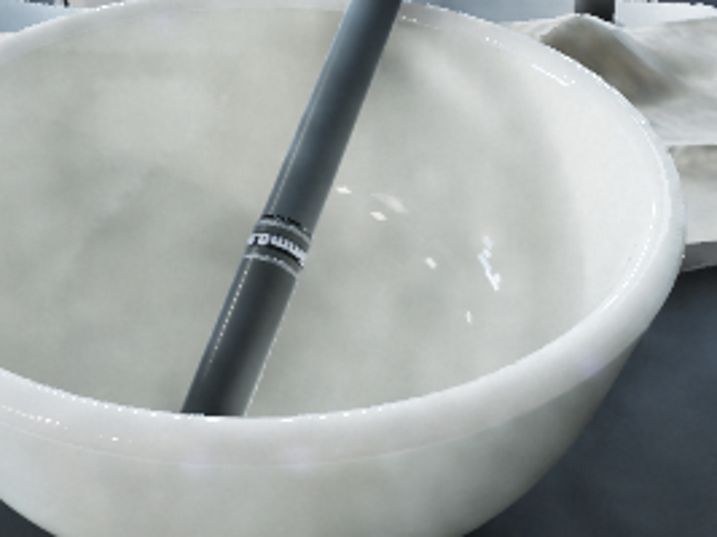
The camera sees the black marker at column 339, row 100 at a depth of 8.2 inches.
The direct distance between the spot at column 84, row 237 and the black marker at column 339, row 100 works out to 2.4 inches.
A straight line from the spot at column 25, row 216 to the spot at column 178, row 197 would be 1.4 inches long.
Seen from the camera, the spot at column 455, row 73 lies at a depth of 8.9 inches.
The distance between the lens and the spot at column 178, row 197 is 9.5 inches.
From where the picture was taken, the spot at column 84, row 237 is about 9.1 inches away.
